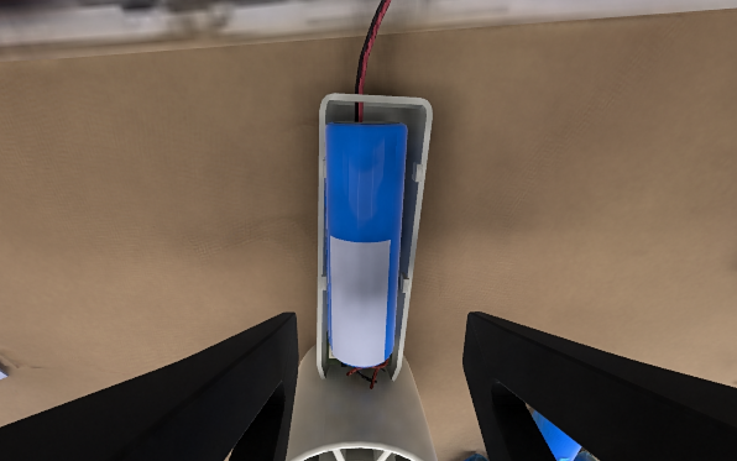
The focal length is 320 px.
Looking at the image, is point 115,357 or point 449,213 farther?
point 115,357

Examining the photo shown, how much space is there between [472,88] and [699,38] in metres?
0.063

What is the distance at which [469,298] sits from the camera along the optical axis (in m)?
0.136

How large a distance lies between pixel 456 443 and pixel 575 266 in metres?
0.124

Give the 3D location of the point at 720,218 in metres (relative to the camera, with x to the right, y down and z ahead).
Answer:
(0.126, -0.005, 0.123)

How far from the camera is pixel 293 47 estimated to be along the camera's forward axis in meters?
0.089

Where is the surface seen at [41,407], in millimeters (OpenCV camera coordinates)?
(-168, 90, 157)

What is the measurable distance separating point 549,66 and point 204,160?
109 millimetres

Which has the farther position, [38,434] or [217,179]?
[217,179]

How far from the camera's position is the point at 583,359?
39mm

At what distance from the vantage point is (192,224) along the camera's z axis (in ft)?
0.372

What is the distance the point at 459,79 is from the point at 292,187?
6.2 centimetres

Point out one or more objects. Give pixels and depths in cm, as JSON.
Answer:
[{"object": "blue battery", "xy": [353, 209], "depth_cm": 8.4}]

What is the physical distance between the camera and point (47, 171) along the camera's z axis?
101 mm

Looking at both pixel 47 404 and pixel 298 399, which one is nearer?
pixel 298 399

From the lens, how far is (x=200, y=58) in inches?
3.50

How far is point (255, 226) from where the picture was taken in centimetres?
11.5

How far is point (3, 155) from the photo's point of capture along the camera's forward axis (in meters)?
0.098
